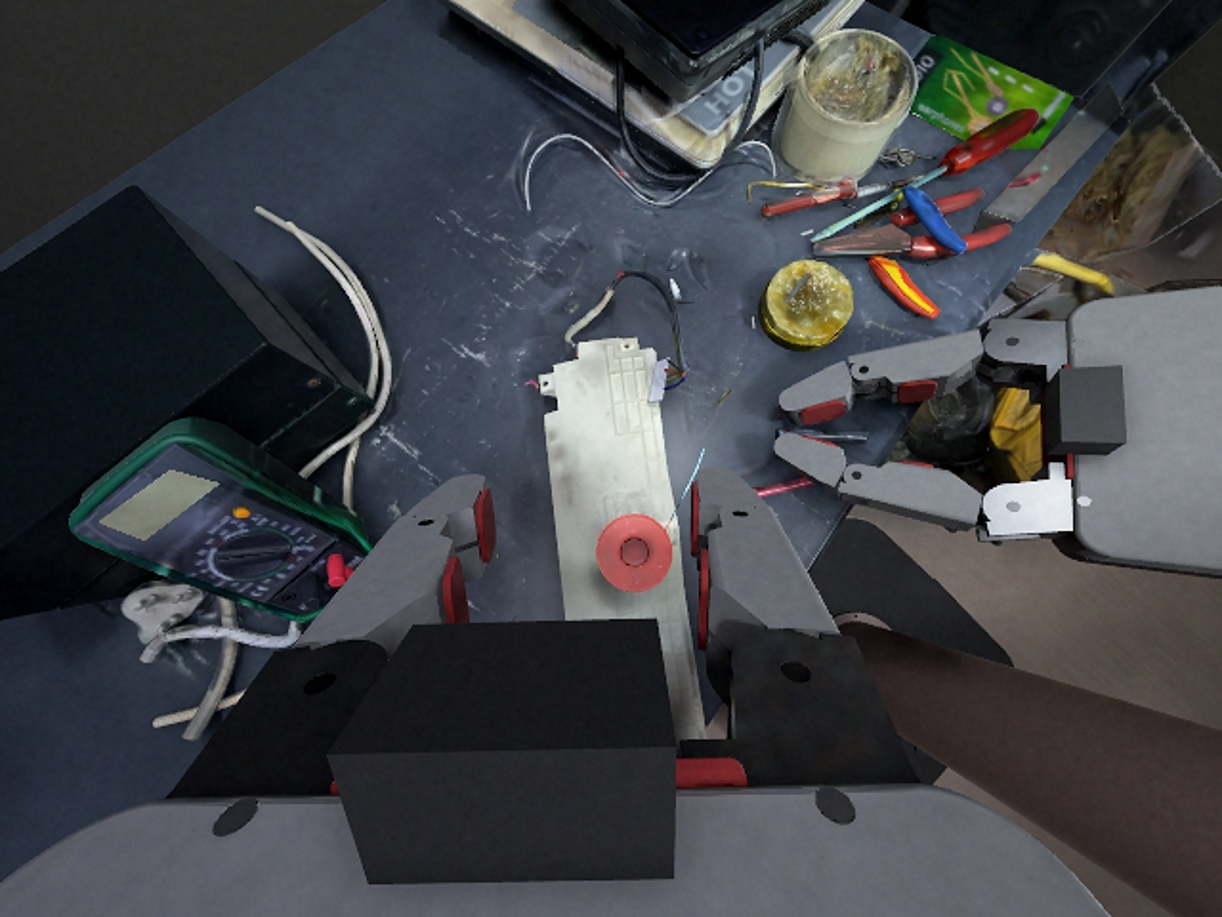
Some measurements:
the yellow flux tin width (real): 7.2 centimetres
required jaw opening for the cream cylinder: 9.8 centimetres
